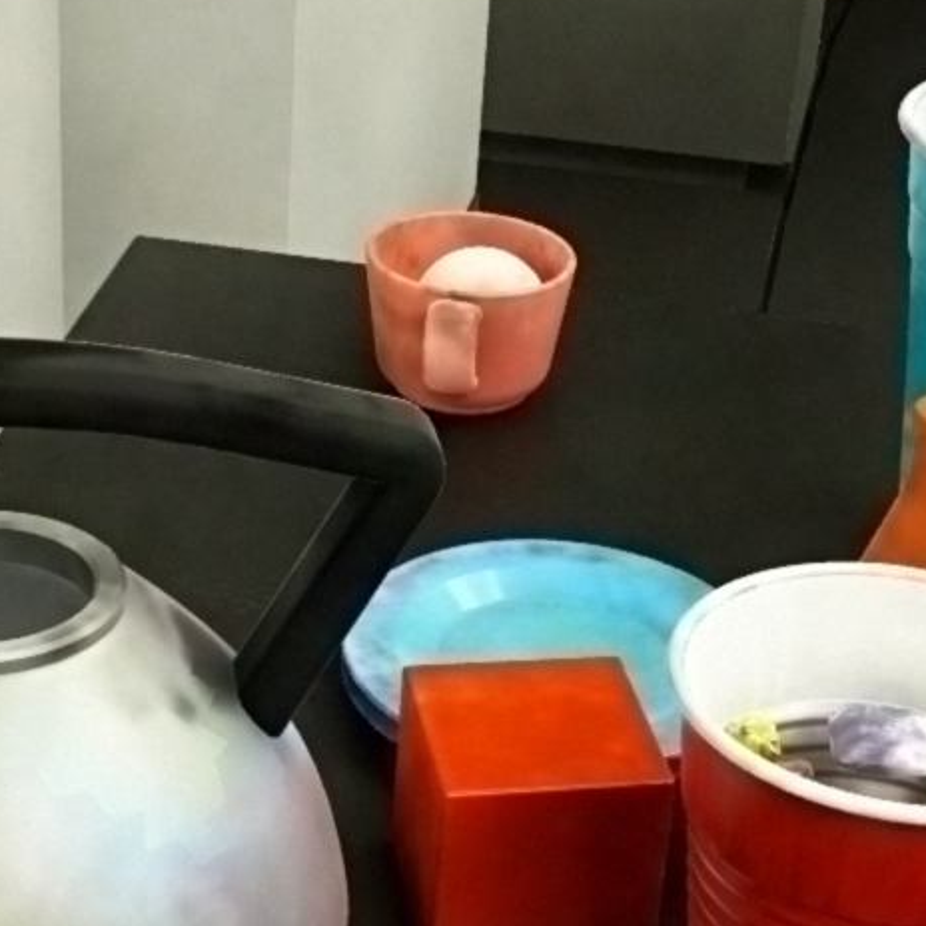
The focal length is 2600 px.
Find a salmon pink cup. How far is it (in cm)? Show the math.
Position in the image: (511, 344)
Opposite edges: (371, 313), (562, 313)
Span in pixels = 562 - 371 = 191 px
True span ~ 5.3 cm
Depth = focal length * true span / span in pixels = 2600 * 5.3 / 191 = 72.1 cm
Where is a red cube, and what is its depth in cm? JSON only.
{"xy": [489, 853], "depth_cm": 50.1}
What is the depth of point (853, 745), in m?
0.448
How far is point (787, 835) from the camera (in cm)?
41.6
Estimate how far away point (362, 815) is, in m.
0.560
